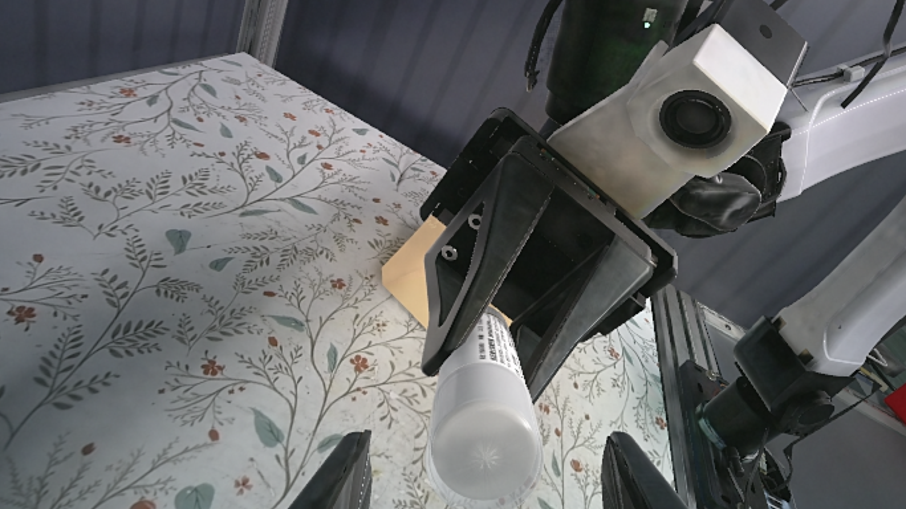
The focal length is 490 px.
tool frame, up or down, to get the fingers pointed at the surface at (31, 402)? down
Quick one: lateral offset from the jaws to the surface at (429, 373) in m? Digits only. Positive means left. +0.017
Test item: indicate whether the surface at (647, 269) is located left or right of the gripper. right
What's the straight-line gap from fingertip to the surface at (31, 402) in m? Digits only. 0.315
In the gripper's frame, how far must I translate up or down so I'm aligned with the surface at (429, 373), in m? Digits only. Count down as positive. +0.021
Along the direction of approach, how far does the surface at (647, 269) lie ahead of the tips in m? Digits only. 0.091
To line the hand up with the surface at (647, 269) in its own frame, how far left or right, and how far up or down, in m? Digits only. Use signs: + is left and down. [-0.060, +0.014]
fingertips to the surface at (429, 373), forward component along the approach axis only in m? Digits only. 0.045
